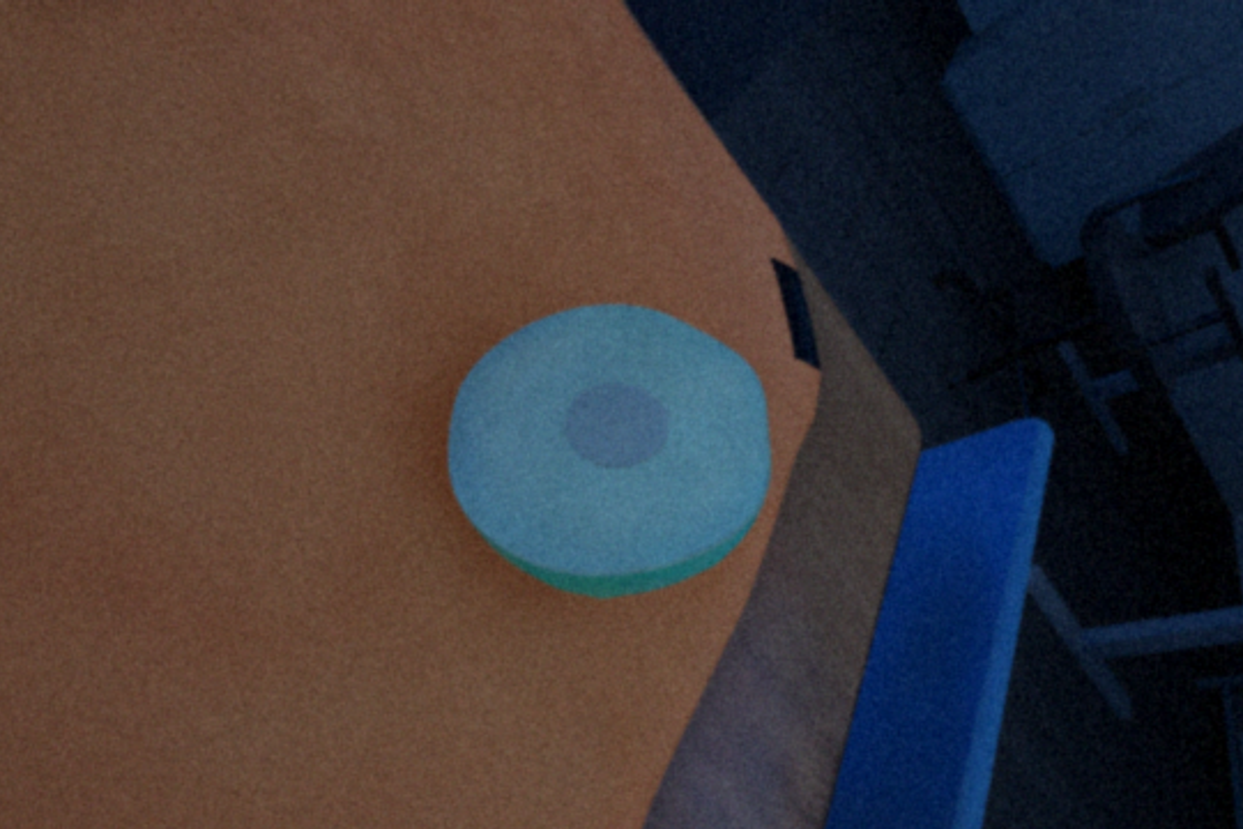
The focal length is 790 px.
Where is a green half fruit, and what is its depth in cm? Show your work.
Location: (608, 505)
Opposite edges: (448, 451), (770, 451)
Size in the image = 770 − 448 = 322 px
Physical size ≈ 5.4 cm
Distance = focal length × physical size ÷ size in the image = 790 × 5.4 ÷ 322 = 13.2 cm
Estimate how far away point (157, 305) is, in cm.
12.0
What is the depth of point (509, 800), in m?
0.138
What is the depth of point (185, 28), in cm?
13.6
